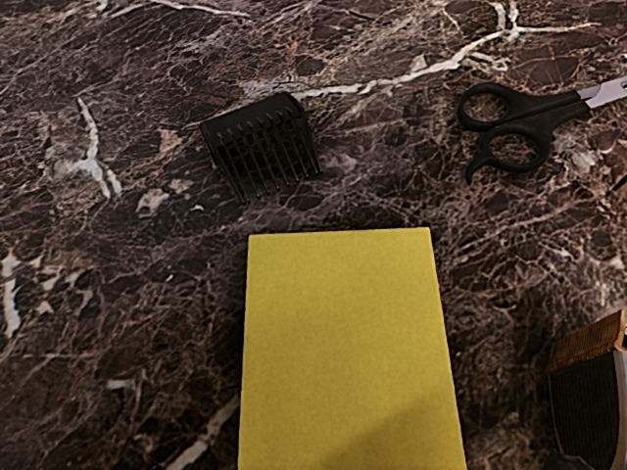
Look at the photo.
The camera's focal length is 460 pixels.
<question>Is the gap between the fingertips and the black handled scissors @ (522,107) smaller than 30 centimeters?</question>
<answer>yes</answer>
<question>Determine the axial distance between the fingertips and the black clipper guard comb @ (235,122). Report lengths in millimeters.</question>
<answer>158 millimeters</answer>
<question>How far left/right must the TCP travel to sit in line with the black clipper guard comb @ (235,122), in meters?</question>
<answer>left by 0.039 meters</answer>
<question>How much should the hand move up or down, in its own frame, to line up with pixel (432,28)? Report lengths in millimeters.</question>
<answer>up by 87 millimeters</answer>
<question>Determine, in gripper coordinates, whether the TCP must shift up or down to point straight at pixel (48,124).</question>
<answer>up</answer>
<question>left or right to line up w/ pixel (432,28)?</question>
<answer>right</answer>
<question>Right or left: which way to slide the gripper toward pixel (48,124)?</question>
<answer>left</answer>
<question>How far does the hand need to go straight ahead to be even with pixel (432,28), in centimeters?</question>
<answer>21.9 centimeters</answer>
